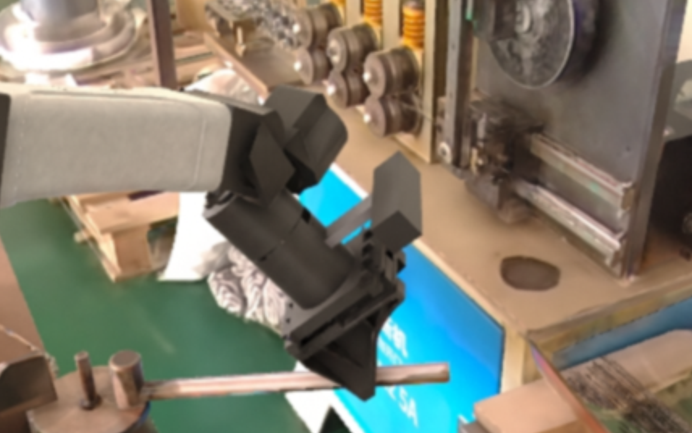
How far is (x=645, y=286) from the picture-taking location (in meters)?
1.09

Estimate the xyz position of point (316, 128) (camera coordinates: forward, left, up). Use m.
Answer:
(0.683, 0.022, 0.065)

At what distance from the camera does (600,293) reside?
3.540ft

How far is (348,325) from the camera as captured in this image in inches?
26.75

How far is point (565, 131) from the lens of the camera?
3.694 feet

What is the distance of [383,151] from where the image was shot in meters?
1.41

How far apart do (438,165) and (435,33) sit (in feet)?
0.65

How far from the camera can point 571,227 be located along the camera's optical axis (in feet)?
3.72

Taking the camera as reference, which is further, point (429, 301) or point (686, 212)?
point (429, 301)

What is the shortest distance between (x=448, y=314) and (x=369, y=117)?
31.9 centimetres

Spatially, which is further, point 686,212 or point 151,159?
point 686,212

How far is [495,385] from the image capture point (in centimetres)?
114.8

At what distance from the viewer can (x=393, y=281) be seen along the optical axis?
0.67 meters

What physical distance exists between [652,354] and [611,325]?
0.06m

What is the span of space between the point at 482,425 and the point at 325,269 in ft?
1.52

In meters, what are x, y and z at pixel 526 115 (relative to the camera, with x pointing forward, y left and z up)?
(1.179, -0.227, 0.127)

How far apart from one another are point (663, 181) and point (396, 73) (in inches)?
16.12

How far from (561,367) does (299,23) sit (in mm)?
716

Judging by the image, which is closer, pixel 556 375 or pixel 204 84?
pixel 556 375

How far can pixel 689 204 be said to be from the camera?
43.73 inches

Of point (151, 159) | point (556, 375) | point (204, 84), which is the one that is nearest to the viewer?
point (151, 159)

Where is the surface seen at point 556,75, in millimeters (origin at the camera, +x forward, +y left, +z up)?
(1047, -236, 158)

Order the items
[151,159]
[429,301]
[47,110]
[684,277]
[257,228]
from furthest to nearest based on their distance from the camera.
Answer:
[429,301] → [684,277] → [257,228] → [151,159] → [47,110]
